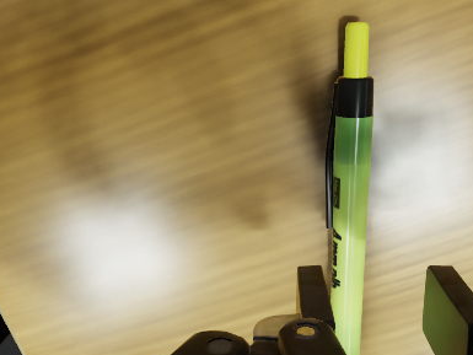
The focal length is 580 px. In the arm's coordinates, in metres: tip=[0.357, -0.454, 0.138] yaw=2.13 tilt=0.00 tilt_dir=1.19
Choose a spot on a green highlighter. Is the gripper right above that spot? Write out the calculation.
Green highlighter: pixel (354, 134)
Spot straight below the gripper: (351, 241)
Gap right in the picture: about 0.000 m
Gap up in the picture: about 0.039 m
Picture right, in the arm's axes = (cos(yaw), sin(yaw)) = (cos(2.13), sin(2.13)) = (-0.531, 0.848)
Picture up, in the arm's axes = (-sin(yaw), cos(yaw)) = (-0.848, -0.531)
Move = gap right * picture right + gap up * picture up = 0.000 * (-0.531, 0.848) + 0.039 * (-0.848, -0.531) = (-0.033, -0.021) m
Goal = tip + move = (0.357, -0.454) + (-0.033, -0.021) = (0.324, -0.475) m
Length of the move = sqrt((-0.033)^2 + (-0.021)^2) = 0.039 m
Lined up (within 0.02 m)? 0.039 >= 0.02, so no
